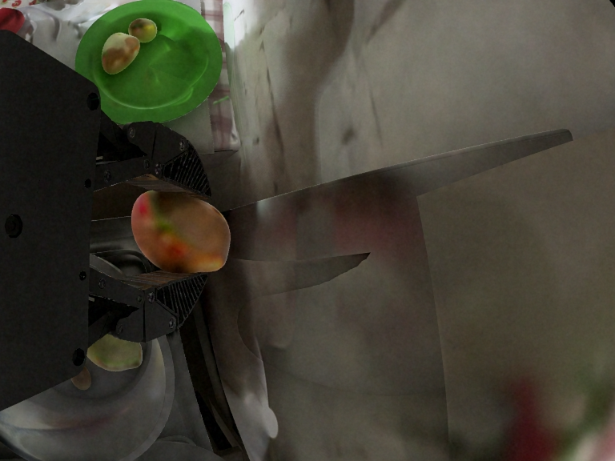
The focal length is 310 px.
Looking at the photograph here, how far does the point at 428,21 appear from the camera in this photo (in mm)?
143

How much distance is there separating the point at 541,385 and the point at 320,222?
0.159 metres

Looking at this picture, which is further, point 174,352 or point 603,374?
point 174,352

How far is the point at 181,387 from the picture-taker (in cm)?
33.5

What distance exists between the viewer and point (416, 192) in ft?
0.496

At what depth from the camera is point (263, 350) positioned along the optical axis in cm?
27.8

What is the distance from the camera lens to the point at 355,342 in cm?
19.4

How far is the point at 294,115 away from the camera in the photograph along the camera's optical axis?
34.0 centimetres

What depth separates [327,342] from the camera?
0.213m

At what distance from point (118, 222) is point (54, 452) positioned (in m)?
0.251

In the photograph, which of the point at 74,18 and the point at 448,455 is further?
the point at 74,18

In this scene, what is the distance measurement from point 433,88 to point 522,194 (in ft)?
0.285

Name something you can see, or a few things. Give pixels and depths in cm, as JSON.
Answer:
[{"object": "rounded oval produce", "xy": [118, 58], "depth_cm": 30.4}]

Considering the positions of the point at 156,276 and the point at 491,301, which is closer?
the point at 491,301

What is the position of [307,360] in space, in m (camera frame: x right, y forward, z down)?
(0.000, 0.232, 0.103)

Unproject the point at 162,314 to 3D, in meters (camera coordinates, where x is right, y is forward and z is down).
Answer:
(-0.069, 0.134, 0.040)

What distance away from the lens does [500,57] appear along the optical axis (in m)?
0.111

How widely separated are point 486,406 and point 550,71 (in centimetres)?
15.7
